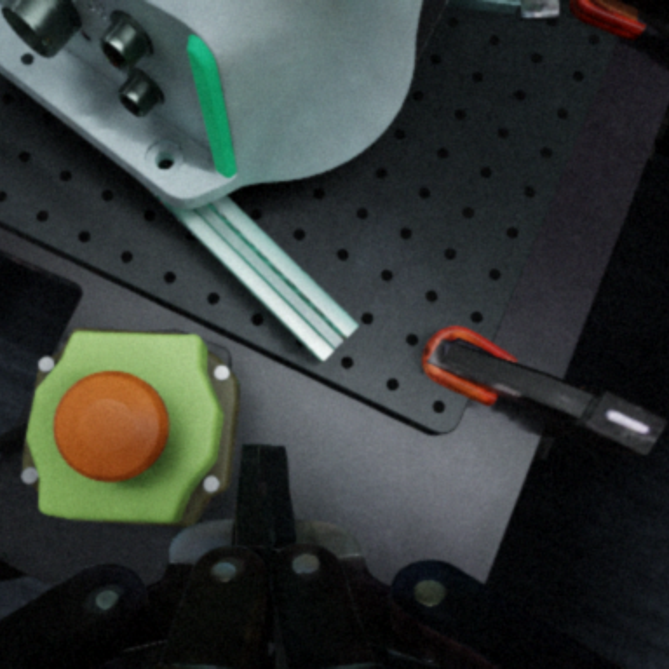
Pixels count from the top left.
(1) Is the stop button at [145, 410] sitting left or right of the fingertips?
[A] left [B] right
Solution: A
(2) Check the distance from my fingertips to the surface at [481, 371].
[A] 16.4 cm [B] 24.0 cm
Solution: A
(3) Is the arm lined up on the surface at [108, 518], give or take 4 cm?
[A] Yes [B] No
Solution: B
(4) What lateral correction lines the TCP up with the surface at [427, 16]?
[A] right 8.1 cm [B] left 8.1 cm
Solution: A
(5) How far ahead of the fingertips is the stop button at [145, 410], measured along the gripper's pointing direction?
[A] 8.7 cm [B] 6.2 cm [C] 12.3 cm [D] 4.4 cm
Solution: B
